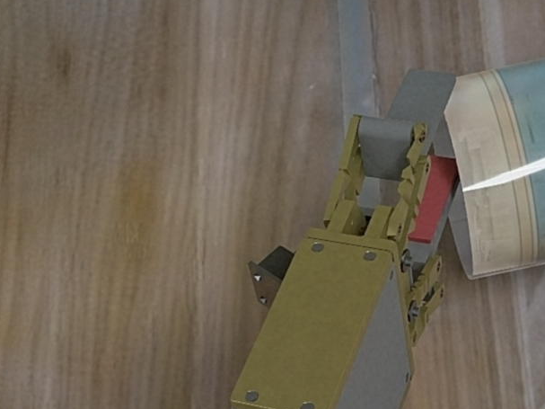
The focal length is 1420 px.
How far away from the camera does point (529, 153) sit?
0.69 m

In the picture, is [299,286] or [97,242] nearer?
[299,286]

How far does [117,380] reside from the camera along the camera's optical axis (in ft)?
2.49

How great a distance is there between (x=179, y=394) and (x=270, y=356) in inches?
8.03

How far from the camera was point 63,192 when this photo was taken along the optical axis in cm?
81.3

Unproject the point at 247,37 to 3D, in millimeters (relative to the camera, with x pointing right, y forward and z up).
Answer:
(-15, 845, 99)

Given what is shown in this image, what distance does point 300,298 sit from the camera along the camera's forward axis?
0.58 metres

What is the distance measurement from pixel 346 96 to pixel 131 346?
190 millimetres

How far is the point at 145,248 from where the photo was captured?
792mm

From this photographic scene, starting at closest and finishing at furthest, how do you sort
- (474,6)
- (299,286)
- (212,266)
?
(299,286) < (212,266) < (474,6)

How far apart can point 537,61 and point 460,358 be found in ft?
0.52

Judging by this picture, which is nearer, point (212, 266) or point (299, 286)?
point (299, 286)

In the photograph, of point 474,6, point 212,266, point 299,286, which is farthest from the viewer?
point 474,6

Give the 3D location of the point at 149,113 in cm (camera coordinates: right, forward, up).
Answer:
(-7.2, 83.0, 5.3)

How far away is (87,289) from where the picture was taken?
785 millimetres

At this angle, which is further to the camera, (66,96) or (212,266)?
(66,96)

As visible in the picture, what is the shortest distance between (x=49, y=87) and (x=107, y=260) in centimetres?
12.0

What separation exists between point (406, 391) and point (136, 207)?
8.94 inches

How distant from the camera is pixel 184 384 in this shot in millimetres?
755

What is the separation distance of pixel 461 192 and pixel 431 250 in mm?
105

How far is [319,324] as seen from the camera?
1.858ft

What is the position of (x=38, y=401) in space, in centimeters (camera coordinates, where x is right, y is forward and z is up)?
(-12.6, 76.0, -10.5)

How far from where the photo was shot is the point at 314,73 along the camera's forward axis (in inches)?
32.66
